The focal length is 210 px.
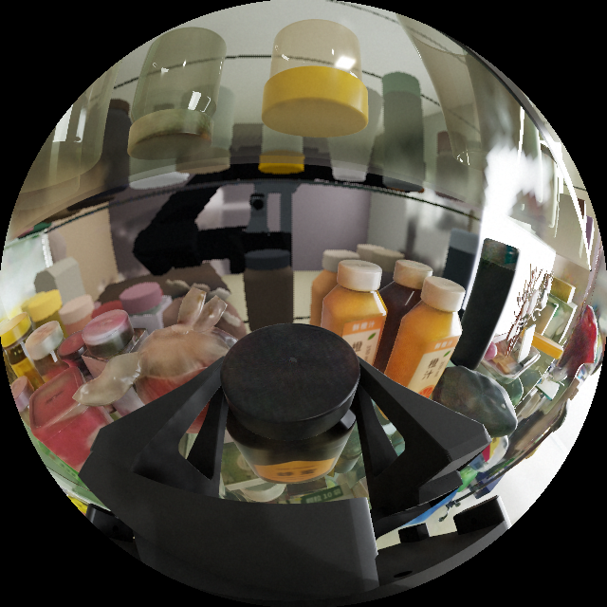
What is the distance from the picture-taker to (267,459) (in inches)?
3.51

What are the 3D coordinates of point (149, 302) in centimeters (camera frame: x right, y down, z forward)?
(-15.9, -0.1, 17.7)

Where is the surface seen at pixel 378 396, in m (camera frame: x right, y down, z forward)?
(0.029, 0.036, 0.072)

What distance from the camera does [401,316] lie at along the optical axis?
0.614 feet

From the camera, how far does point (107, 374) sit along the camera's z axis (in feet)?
0.323

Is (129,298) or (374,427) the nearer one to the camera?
(374,427)

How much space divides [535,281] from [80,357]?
2.123 feet

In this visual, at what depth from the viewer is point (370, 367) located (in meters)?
0.089

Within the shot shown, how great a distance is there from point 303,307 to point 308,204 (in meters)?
0.102

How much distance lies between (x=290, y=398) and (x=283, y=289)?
0.137 metres

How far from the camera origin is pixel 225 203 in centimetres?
15.6

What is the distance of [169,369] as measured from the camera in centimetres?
13.9

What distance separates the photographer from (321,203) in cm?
17.3

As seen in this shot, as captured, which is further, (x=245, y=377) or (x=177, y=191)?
(x=177, y=191)

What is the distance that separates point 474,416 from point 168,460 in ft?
0.948

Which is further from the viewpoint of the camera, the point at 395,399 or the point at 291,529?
the point at 395,399

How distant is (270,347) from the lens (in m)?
0.104
